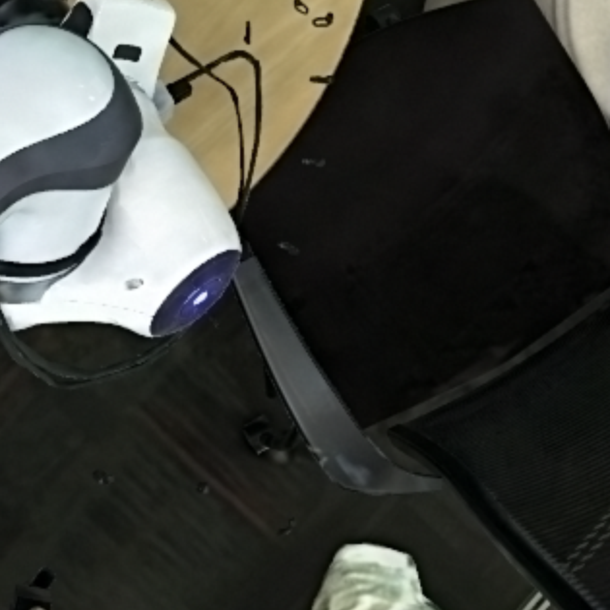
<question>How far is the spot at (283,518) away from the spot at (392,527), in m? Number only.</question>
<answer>0.20</answer>
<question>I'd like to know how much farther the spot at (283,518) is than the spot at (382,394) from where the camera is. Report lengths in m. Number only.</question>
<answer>0.48</answer>
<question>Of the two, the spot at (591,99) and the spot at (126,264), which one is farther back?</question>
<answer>spot at (591,99)</answer>
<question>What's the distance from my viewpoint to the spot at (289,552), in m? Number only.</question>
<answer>1.93</answer>
